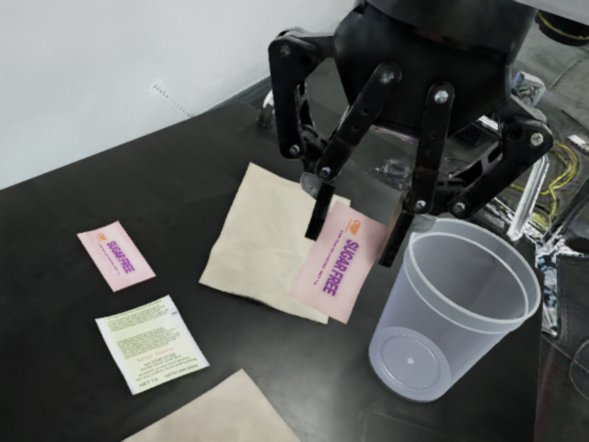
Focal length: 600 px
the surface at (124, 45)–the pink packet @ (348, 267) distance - 57.9 inches
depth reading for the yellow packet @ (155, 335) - 16.3 inches
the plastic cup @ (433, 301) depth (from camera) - 14.5 inches
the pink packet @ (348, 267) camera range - 13.1 inches
